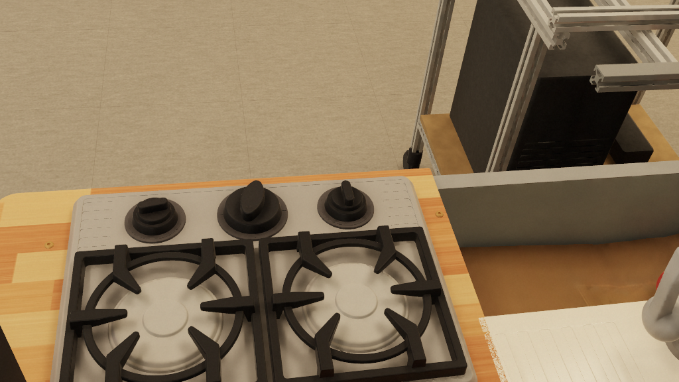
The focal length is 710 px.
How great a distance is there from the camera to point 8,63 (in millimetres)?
1583

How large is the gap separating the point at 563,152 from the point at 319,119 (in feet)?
2.034

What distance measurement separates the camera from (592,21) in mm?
779

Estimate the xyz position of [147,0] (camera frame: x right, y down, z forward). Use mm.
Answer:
(-492, -487, 1808)

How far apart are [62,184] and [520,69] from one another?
89.2cm

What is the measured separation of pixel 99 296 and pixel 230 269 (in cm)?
9.8

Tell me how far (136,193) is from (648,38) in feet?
1.912

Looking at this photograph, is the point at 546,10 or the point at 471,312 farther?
the point at 546,10

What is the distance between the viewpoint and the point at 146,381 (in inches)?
18.05

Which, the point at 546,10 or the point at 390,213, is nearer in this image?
the point at 390,213

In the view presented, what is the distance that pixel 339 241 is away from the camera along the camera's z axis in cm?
55.5

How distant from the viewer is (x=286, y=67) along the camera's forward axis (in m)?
1.653

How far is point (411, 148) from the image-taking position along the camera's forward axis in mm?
1370

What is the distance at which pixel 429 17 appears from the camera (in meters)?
1.857

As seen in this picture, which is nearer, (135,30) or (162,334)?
(162,334)

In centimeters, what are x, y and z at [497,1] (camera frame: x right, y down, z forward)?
(23.8, -28.5, 106.0)

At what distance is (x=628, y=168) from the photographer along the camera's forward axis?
70.0cm
